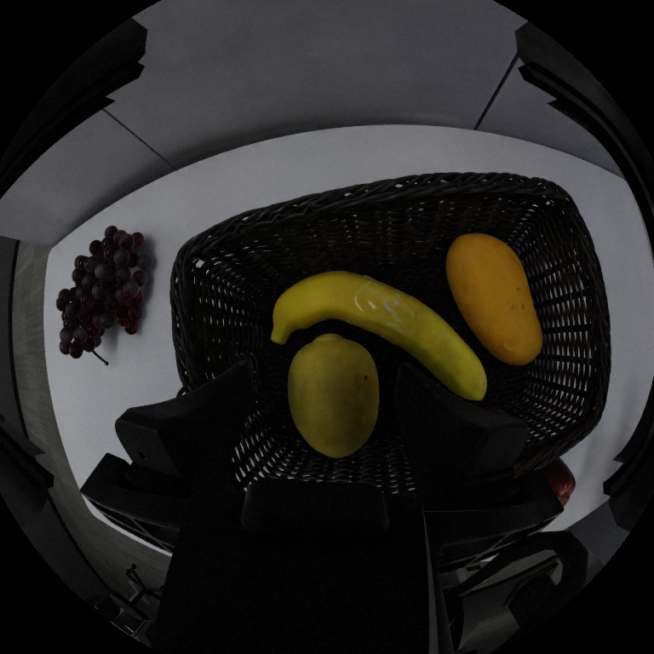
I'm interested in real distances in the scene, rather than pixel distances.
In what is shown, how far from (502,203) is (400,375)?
0.452 feet

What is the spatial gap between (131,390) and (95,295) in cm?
12.5

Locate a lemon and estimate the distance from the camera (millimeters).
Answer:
(334, 382), 140 millimeters

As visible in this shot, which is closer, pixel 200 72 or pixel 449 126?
pixel 200 72

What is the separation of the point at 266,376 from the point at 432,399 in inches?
5.82

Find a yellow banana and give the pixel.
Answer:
(436, 352)

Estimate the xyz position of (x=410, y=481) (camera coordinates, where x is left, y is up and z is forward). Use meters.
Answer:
(-0.055, -0.101, 0.137)

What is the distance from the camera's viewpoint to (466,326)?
0.616 feet

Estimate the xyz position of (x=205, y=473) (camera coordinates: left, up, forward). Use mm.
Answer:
(41, -49, 68)

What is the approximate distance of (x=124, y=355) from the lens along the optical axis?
0.244 meters

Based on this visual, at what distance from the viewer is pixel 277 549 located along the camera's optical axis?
0.025 m

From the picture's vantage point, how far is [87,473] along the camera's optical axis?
0.867 feet

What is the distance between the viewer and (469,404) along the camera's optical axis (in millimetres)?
75

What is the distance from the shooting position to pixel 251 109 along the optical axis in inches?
7.37

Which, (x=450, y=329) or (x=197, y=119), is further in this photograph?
(x=197, y=119)

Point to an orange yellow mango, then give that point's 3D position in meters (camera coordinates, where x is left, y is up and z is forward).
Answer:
(511, 335), at (-0.134, -0.006, 0.149)

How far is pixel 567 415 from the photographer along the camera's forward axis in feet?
0.405

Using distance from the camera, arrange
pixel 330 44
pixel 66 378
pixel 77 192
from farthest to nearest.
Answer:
pixel 66 378, pixel 77 192, pixel 330 44

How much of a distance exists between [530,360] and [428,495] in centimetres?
15.7

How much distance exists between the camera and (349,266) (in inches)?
7.31
